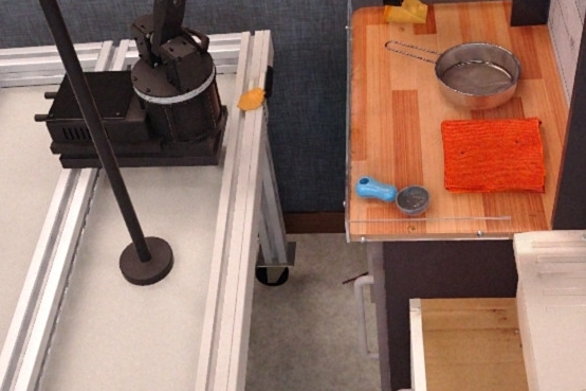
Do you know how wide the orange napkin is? Approximately 10.6 cm.
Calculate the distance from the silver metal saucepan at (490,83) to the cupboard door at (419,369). My estimate is 35.3 cm.
